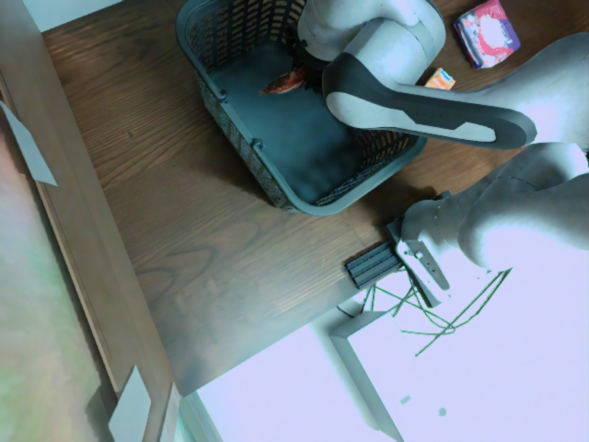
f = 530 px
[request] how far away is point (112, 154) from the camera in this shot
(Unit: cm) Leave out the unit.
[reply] 111.3
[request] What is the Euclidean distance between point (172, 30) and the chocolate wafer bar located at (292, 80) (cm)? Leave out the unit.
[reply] 43.1
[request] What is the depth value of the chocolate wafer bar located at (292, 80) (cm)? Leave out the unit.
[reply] 89.8
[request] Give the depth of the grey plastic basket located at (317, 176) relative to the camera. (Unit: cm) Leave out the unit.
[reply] 116.0
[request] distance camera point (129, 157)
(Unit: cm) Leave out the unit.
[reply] 111.9
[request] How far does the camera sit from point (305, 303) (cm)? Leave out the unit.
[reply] 113.8
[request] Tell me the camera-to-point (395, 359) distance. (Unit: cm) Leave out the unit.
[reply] 166.7
